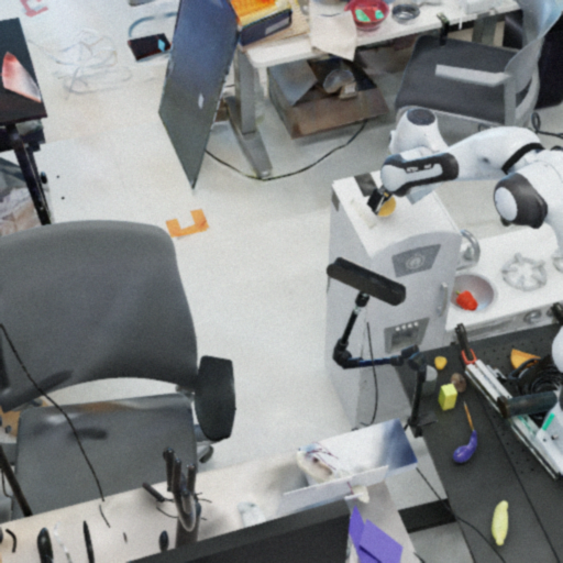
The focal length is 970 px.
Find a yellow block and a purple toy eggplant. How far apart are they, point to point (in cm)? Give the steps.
Yellow block: pixel (448, 394), depth ≈ 224.1 cm
Purple toy eggplant: pixel (459, 456), depth ≈ 216.6 cm
Gap in the image plane ≈ 13.2 cm
Depth gap = 224.1 - 216.6 = 7.5 cm
Straight-line distance = sqrt(gap in the image plane^2 + depth gap^2) = sqrt(13.2^2 + 7.5^2) = 15.2 cm
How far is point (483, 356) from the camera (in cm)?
237.2
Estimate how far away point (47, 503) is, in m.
2.37
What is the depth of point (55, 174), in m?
3.91
